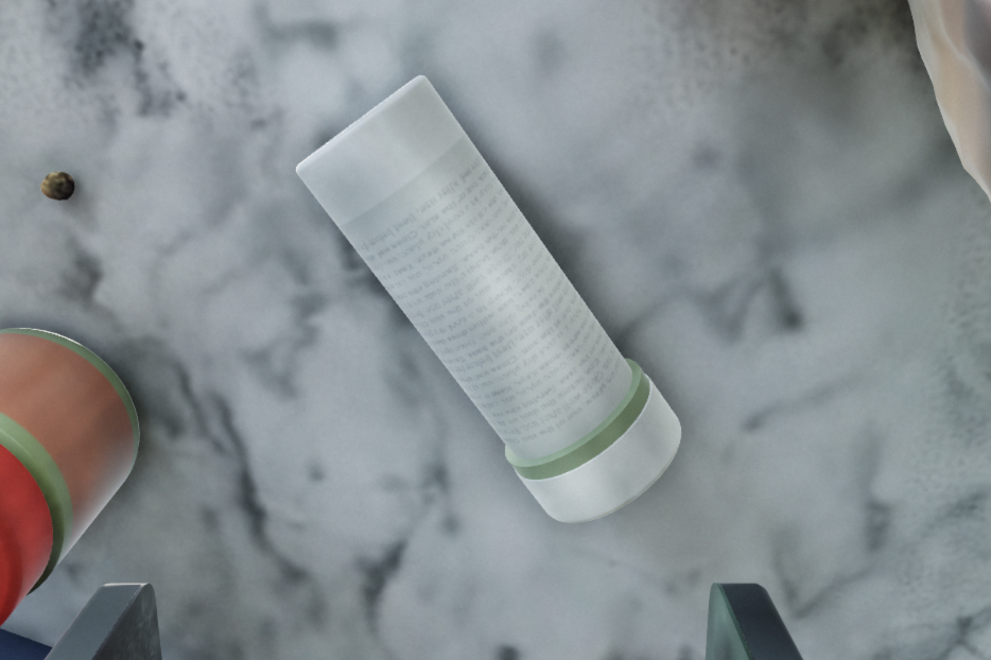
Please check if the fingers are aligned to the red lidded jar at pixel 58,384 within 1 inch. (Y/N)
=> N
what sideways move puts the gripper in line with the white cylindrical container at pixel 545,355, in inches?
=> right: 0.7
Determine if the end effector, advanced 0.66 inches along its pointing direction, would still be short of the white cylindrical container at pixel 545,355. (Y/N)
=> Y
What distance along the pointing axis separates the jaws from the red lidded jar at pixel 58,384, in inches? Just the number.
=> 2.1
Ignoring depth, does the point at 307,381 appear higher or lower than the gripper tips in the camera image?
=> higher
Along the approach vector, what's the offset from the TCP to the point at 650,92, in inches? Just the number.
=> 2.6
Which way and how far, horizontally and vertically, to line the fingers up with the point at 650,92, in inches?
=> right: 1.6; up: 2.8
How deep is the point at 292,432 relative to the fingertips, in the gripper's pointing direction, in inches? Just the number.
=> 2.9
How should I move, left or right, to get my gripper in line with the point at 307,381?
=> left
